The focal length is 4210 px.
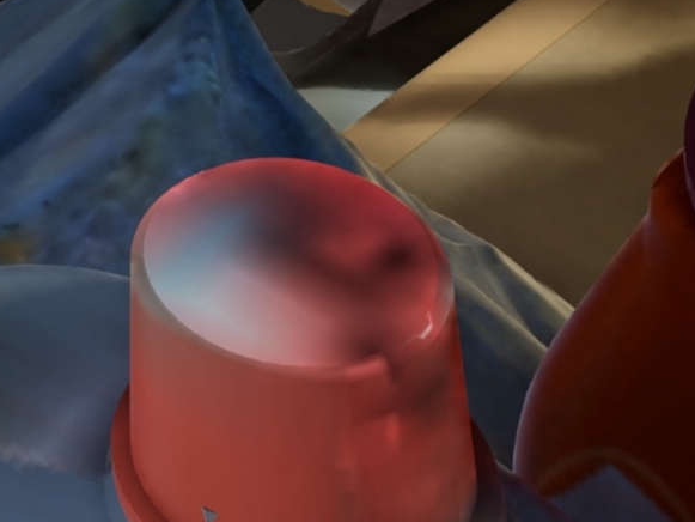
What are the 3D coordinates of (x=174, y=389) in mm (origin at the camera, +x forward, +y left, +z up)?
(608, 25, -19)

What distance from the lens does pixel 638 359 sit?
2.384 feet

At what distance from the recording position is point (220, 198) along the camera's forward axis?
0.617 metres

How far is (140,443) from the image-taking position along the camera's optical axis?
0.626 m

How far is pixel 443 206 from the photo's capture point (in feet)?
3.518

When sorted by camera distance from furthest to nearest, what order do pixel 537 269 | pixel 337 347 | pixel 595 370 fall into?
pixel 537 269, pixel 595 370, pixel 337 347

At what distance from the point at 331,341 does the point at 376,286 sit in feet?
0.038

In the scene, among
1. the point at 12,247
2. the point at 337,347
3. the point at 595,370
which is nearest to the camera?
the point at 337,347

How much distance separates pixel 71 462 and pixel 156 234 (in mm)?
57

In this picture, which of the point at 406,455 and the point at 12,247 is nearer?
the point at 406,455

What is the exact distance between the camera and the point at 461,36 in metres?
1.234

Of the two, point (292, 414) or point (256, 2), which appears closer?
point (292, 414)

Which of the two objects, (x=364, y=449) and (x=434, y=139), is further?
(x=434, y=139)

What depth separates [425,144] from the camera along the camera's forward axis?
3.578 feet

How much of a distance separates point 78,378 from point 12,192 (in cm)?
24.8

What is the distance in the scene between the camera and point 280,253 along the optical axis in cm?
60.8

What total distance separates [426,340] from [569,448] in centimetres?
15.1

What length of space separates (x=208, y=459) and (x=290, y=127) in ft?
1.060

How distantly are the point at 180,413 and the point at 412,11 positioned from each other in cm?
63.1

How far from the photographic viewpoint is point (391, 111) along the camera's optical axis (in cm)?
110.1

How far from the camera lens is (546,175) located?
3.538 feet

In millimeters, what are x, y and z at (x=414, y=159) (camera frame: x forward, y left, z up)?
(1086, -17, 26)

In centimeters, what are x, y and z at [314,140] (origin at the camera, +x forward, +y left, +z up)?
(93.4, 0.7, 2.7)
